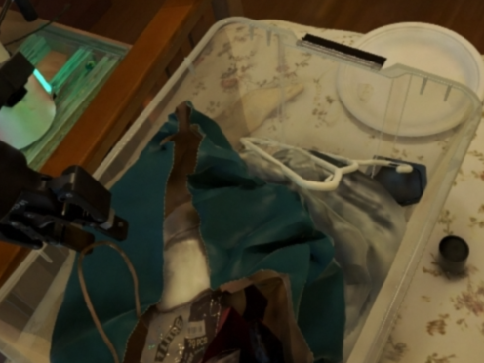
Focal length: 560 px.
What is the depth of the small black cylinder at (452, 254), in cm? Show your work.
Actual size ≈ 5.6 cm
Edge pixels: (448, 273), (457, 236)
Size in pixels = sqrt((457 - 448)^2 + (273 - 236)^2) = 38 px
Depth = focal length * actual size / size in pixels = 560 * 5.6 / 38 = 82.5 cm
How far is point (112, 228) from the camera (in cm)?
54.8
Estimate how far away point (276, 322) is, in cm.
59.2
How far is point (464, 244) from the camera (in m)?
0.790
